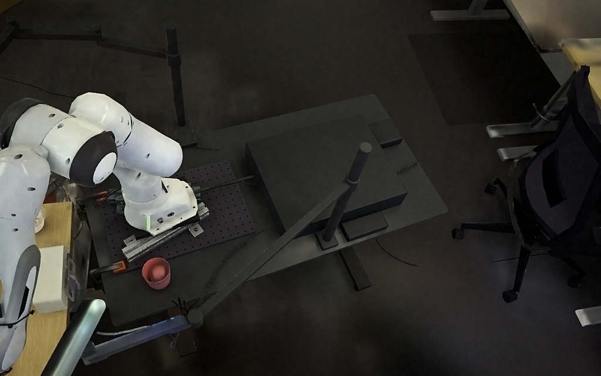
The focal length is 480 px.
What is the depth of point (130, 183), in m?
1.300
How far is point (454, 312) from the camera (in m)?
2.342
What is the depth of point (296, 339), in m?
2.166
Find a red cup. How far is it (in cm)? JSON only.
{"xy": [162, 261], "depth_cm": 144.6}
